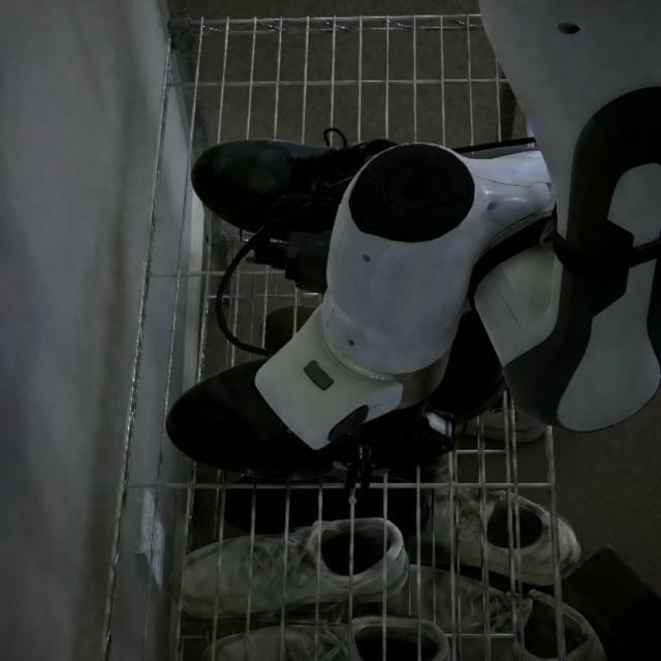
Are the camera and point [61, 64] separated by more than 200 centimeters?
No
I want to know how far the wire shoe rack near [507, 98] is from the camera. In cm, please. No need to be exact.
168
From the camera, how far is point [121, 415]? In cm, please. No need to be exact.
150
